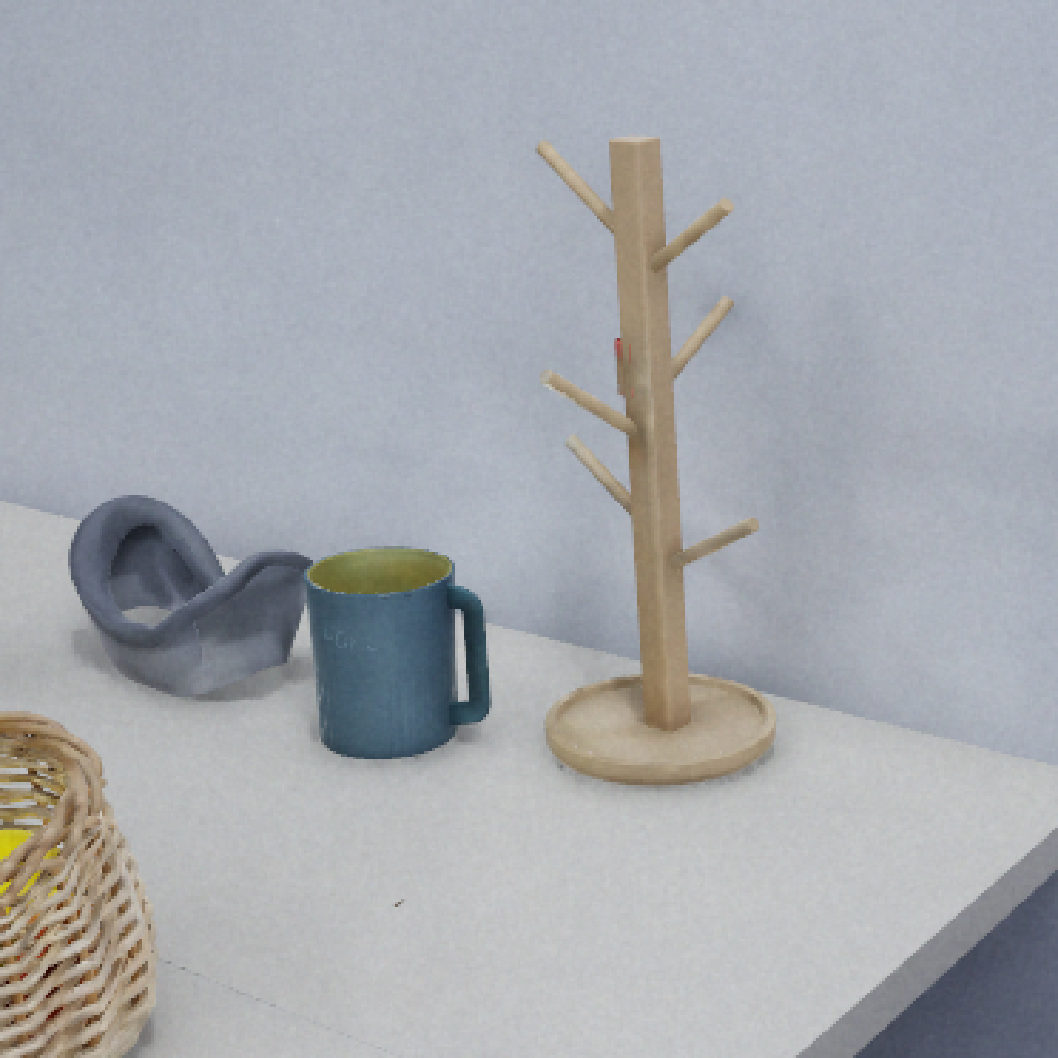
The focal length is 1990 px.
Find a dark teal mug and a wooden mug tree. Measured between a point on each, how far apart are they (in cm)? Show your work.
Dark teal mug: pixel (391, 675), depth: about 105.9 cm
Wooden mug tree: pixel (695, 740), depth: about 107.7 cm
Offset in the image plane: about 16.5 cm
Depth offset = 107.7 - 105.9 = 1.8 cm
Straight-line distance = sqrt(offset in the image plane^2 + depth offset^2) = sqrt(16.5^2 + 1.8^2) = 16.6 cm
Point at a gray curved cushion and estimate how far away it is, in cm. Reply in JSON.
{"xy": [223, 624], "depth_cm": 112.8}
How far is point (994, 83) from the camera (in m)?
0.993
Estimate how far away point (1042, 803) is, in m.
1.027
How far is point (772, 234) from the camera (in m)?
1.086
